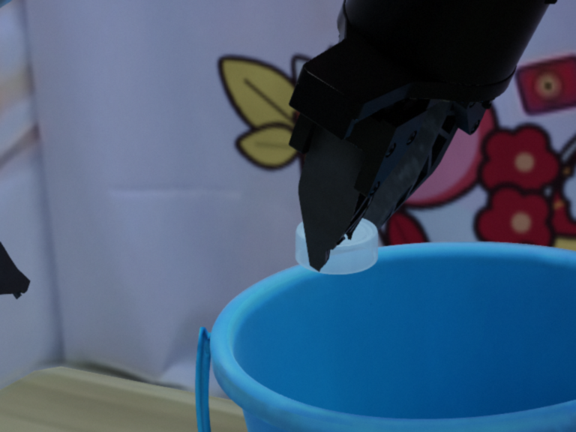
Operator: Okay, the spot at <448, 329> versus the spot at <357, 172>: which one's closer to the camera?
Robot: spot at <357, 172>
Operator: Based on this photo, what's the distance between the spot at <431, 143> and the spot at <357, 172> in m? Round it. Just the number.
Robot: 0.06
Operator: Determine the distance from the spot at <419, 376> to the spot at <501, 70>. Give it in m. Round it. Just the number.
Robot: 0.27
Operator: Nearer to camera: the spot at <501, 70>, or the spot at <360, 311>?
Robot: spot at <501, 70>
